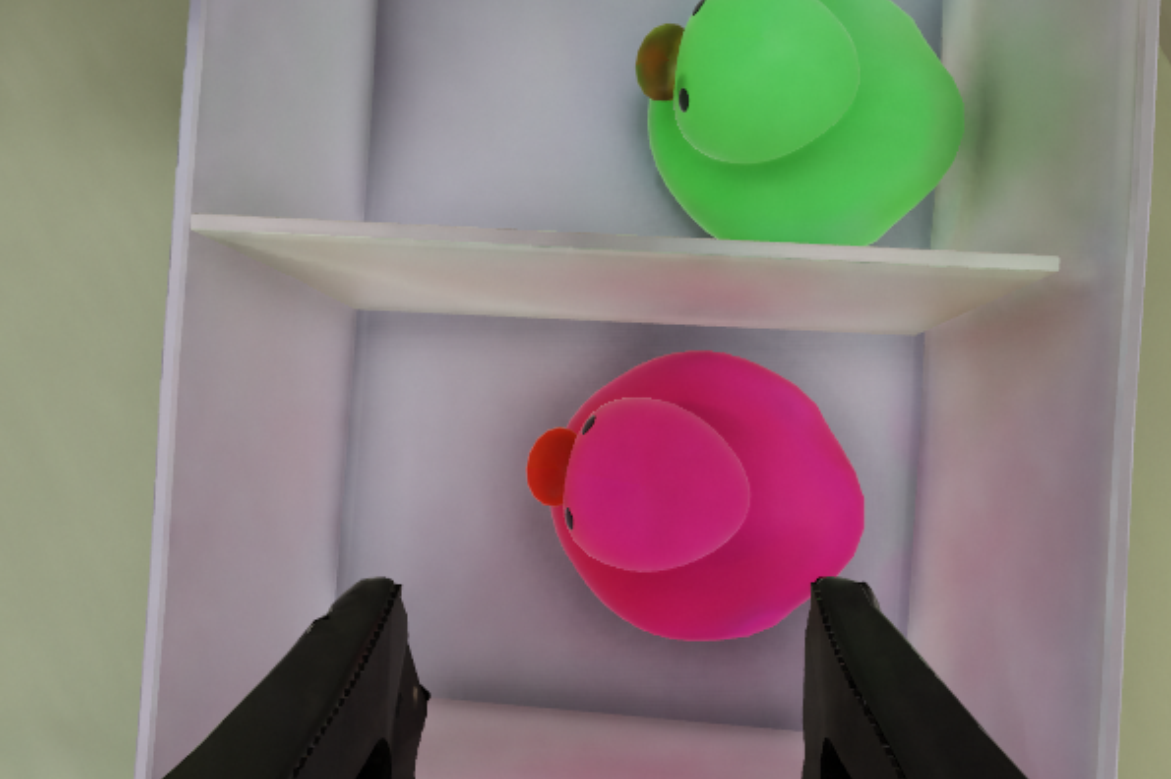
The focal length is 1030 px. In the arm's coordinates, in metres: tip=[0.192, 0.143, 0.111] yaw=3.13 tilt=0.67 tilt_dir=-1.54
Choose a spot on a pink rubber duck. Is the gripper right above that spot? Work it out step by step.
Pink rubber duck: at (656, 508)
Where the gripper would land: (626, 565)
Gap right in the picture ≈ 0.004 m
Gap up in the picture ≈ 0.009 m
Picture right, in the arm's axes = (cos(yaw), sin(yaw)) = (cos(3.13), sin(3.13)) = (-1.000, 0.012)
Picture up, in the arm's axes = (-sin(yaw), cos(yaw)) = (-0.012, -1.000)
Move = gap right · picture right + gap up · picture up = 0.004 · (-1.000, 0.012) + 0.009 · (-0.012, -1.000) = (-0.004, -0.009) m
New position = tip + move = (0.192, 0.143) + (-0.004, -0.009) = (0.188, 0.134) m
Distance to move = √((-0.004)² + (-0.009)²) = 0.010 m
Lined up (within 0.02 m)? 0.010 < 0.02, so yes
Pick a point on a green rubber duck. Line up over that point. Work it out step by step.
Green rubber duck: at (774, 101)
Where the gripper would land: (626, 565)
Gap right in the picture ≈ 0.021 m
Gap up in the picture ≈ 0.066 m
Picture right, in the arm's axes = (cos(yaw), sin(yaw)) = (cos(3.13), sin(3.13)) = (-1.000, 0.012)
Picture up, in the arm's axes = (-sin(yaw), cos(yaw)) = (-0.012, -1.000)
Move = gap right · picture right + gap up · picture up = 0.021 · (-1.000, 0.012) + 0.066 · (-0.012, -1.000) = (-0.022, -0.066) m
New position = tip + move = (0.192, 0.143) + (-0.022, -0.066) = (0.170, 0.077) m
Distance to move = √((-0.022)² + (-0.066)²) = 0.070 m
Already lined up (within 0.02 m)? 0.070 ≥ 0.02, so no
